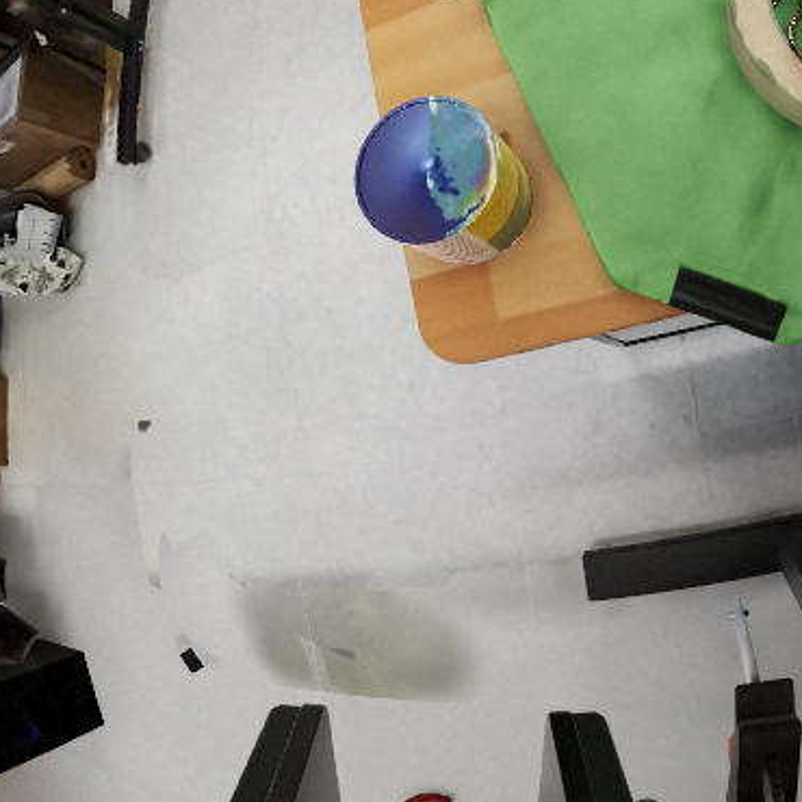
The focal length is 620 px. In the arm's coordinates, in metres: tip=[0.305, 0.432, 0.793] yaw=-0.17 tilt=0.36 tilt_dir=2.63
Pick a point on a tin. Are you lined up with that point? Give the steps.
Tin: at (445, 144)
Spot straight below the gripper: (653, 407)
Offset right in the image ≈ -0.059 m
Offset up in the image ≈ 0.144 m
Image right, in the arm's axes = (cos(yaw), sin(yaw)) = (cos(-0.17), sin(-0.17)) = (0.986, -0.169)
Image up, in the arm's axes = (-sin(yaw), cos(yaw)) = (0.169, 0.986)
Move = offset right × image right + offset up × image up = -0.059 × (0.986, -0.169) + 0.144 × (0.169, 0.986) = (-0.034, 0.152) m
Goal = tip + move = (0.305, 0.432) + (-0.034, 0.152) = (0.271, 0.584) m
Length of the move = √((-0.034)² + 0.152²) = 0.156 m
Lined up (within 0.02 m)? 0.156 ≥ 0.02, so no
